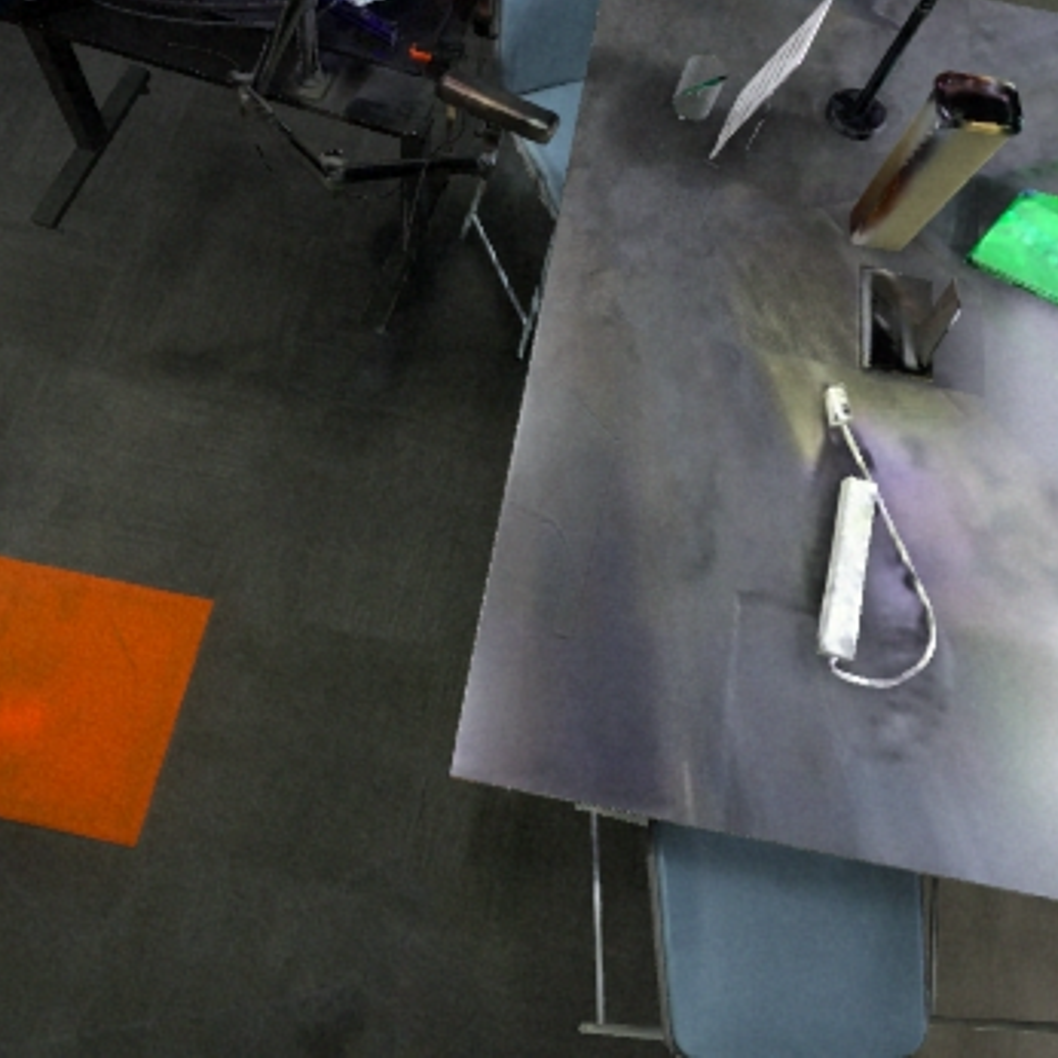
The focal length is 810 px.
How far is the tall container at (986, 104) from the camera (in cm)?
125.8
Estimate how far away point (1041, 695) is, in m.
1.224
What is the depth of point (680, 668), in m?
1.207
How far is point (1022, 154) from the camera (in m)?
1.619
